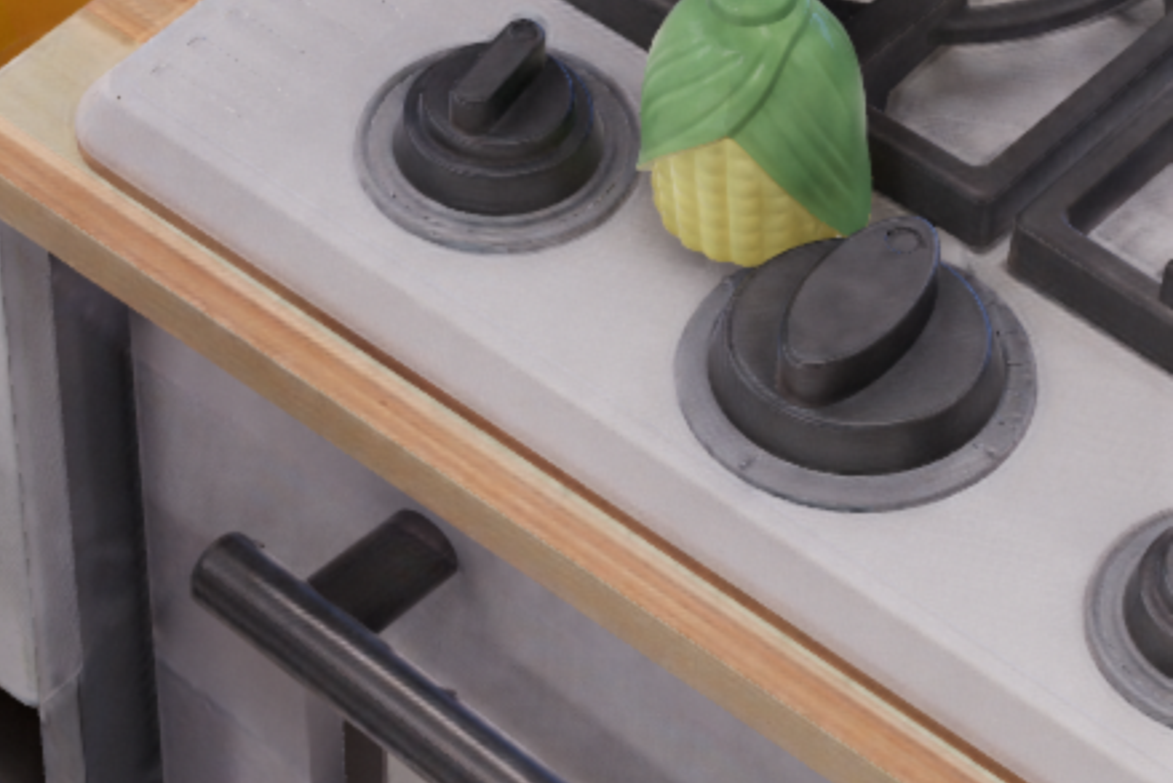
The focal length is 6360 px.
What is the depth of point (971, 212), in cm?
106.1
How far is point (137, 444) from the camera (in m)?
1.198
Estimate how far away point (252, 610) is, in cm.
111.1
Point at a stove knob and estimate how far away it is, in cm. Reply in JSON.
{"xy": [810, 370], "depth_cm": 102.0}
